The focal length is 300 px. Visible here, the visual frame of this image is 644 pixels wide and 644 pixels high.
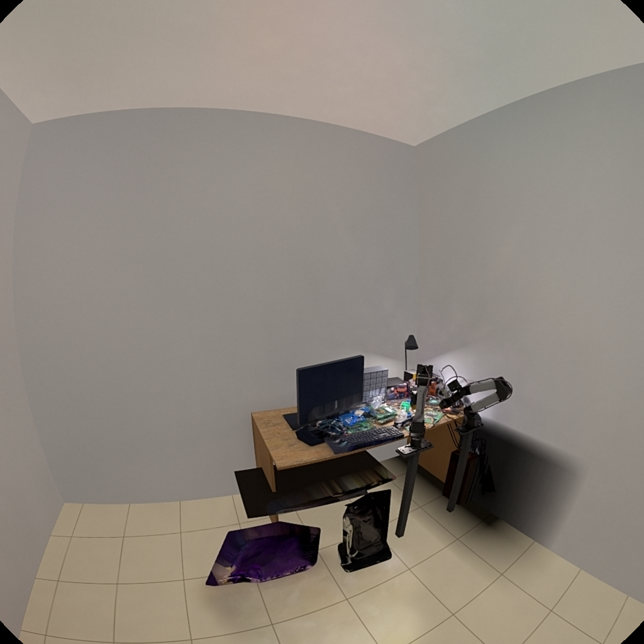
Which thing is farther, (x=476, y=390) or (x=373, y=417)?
(x=373, y=417)

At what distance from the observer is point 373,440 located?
155.1 centimetres

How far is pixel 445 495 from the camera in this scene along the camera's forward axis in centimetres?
192.7

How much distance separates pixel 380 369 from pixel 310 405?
26.47 inches

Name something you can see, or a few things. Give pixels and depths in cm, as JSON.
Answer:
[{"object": "glossy black bag", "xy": [365, 549], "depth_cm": 141.7}, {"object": "computer screen", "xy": [317, 398], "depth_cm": 168.2}, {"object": "dark purple sheet", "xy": [258, 551], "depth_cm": 128.8}, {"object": "black keyboard", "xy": [355, 443], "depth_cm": 152.0}]

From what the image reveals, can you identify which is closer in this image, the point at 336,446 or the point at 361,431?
the point at 336,446

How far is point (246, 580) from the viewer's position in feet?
3.905

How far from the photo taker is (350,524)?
1.468 metres

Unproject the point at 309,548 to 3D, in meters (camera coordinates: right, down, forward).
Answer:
(-0.074, 1.295, 1.398)

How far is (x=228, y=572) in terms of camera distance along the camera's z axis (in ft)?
3.868

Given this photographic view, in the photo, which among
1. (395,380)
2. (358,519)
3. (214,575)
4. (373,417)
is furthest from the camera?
(395,380)

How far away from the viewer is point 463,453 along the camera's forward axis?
5.513 feet

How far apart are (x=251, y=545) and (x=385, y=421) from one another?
1.108 meters

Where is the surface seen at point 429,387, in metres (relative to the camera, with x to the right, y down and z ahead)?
(0.803, 0.489, 2.122)

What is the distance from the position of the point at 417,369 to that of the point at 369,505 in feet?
2.899

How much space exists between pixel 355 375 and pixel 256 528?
1102 millimetres

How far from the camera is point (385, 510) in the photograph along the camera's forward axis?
1.609 meters

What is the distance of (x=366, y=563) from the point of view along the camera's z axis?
135.4cm
